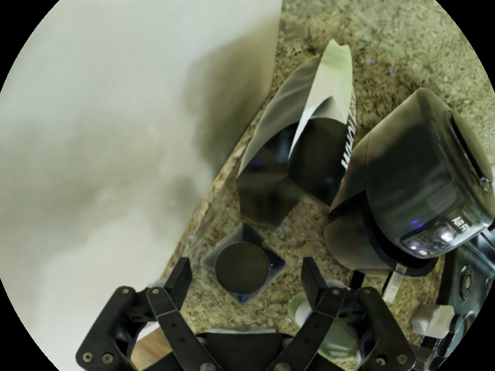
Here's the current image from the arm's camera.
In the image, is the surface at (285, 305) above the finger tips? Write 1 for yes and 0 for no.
0
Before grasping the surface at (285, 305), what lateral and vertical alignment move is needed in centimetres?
right by 8.6; down by 23.8
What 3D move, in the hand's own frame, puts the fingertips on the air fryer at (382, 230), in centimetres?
right by 21.4; down by 2.8; forward by 8.4
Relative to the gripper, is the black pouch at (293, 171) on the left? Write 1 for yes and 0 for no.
0
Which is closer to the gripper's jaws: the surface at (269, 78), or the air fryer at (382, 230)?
air fryer at (382, 230)
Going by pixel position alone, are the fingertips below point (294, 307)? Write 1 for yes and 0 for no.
0
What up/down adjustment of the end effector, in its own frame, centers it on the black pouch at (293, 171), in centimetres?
up by 7.0
